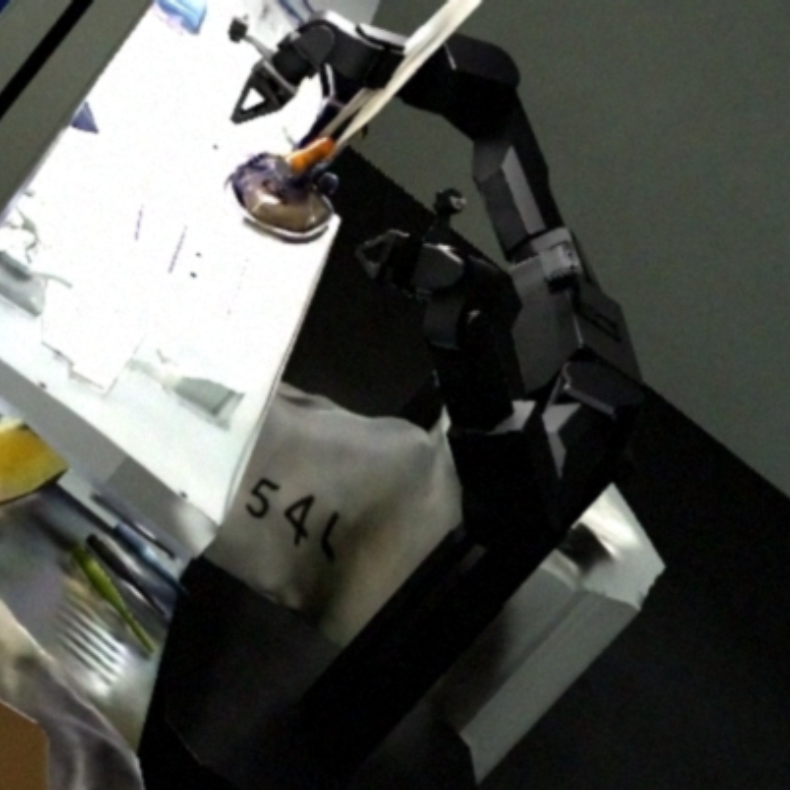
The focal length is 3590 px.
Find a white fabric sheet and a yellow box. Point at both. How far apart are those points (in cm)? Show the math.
White fabric sheet: at (219, 272), depth ≈ 490.4 cm
Yellow box: at (22, 470), depth ≈ 400.4 cm
Offset across the image ≈ 34.5 cm
Depth offset = 490.4 - 400.4 = 90.0 cm
Straight-line distance = sqrt(offset across the image^2 + depth offset^2) = sqrt(34.5^2 + 90.0^2) = 96.4 cm
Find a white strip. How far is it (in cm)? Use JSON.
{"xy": [91, 305], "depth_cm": 449.6}
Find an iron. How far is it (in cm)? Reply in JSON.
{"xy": [272, 209], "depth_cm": 514.6}
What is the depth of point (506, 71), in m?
5.29
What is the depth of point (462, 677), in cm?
570.3
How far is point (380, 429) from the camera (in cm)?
578.6
